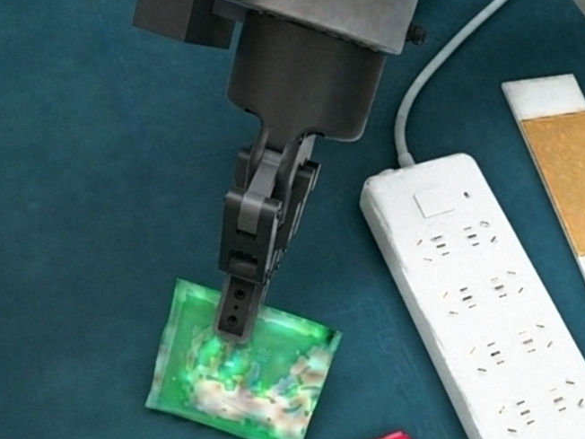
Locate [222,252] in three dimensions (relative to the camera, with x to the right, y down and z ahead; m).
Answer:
(-0.035, 0.017, 0.368)

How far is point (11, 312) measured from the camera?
1.559 feet

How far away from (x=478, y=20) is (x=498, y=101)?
0.08m

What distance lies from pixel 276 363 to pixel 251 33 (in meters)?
0.18

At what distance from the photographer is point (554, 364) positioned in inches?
18.00

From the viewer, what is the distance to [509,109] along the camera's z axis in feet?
1.96

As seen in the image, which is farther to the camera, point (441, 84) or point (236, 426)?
point (441, 84)

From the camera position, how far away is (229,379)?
1.394 feet

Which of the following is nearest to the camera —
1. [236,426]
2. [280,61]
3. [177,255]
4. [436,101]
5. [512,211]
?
[280,61]

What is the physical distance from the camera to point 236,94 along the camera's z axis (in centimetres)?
36.7

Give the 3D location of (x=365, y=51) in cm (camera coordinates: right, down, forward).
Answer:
(3.6, -8.1, 35.5)

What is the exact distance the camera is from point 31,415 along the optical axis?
17.47 inches

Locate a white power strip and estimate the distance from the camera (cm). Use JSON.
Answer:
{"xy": [434, 240], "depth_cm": 49.7}

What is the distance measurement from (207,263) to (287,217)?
136 millimetres

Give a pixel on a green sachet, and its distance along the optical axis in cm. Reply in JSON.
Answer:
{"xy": [210, 386], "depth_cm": 42.9}

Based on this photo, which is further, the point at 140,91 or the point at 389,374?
the point at 140,91

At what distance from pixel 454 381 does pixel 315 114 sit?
20.1 cm

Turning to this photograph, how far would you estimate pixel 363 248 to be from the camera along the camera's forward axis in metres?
0.52

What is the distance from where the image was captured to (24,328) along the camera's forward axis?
0.47 meters
